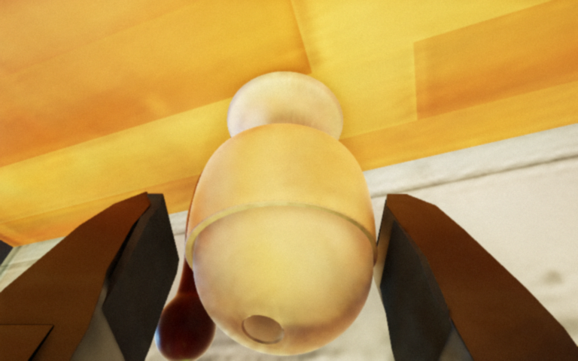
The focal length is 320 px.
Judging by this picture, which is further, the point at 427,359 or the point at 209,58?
the point at 209,58

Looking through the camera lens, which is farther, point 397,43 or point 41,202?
point 41,202

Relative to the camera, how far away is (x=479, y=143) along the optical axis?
0.405ft

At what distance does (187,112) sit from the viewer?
11.4cm

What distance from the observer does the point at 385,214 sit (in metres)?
0.072

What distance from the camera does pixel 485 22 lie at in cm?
9.2

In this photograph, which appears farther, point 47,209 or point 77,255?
point 47,209

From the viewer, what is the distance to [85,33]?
0.094m

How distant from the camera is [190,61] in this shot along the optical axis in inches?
3.95

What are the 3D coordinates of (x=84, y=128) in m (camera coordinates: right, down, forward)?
(-0.077, -0.020, 0.120)

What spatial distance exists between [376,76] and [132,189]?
0.114m

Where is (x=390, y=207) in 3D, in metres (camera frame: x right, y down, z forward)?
(0.023, 0.006, 0.071)

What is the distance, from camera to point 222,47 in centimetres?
9.7

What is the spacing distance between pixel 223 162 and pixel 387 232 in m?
0.040

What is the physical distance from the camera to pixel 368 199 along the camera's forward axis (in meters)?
0.075

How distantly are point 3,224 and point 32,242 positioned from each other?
1.8 cm
